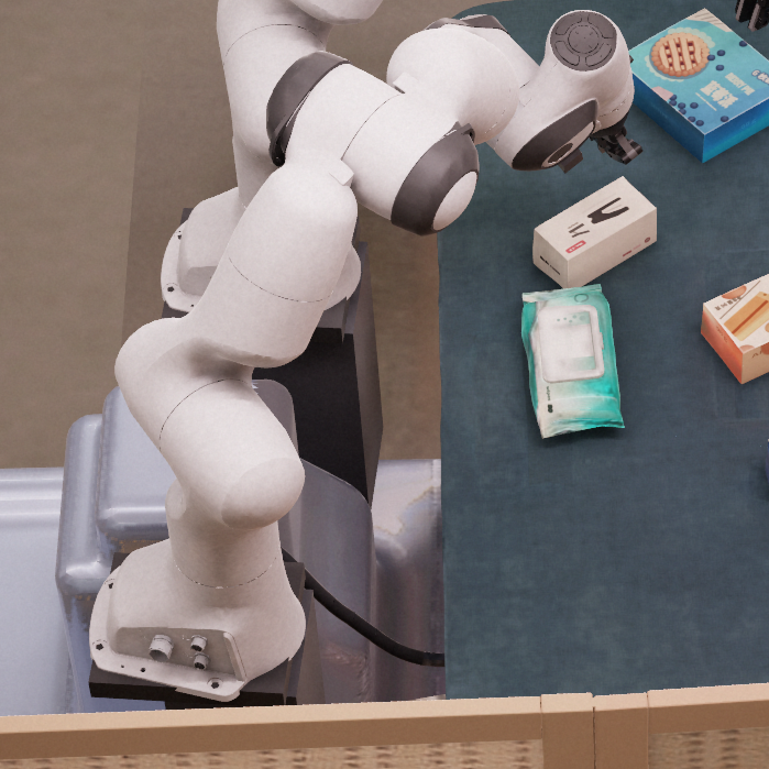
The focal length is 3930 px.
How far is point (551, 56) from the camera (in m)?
4.061
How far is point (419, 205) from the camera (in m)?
3.704
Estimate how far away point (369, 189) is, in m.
3.723
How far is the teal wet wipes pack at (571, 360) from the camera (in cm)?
429.1
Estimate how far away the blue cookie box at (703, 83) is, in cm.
478.2
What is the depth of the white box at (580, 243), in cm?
442.1
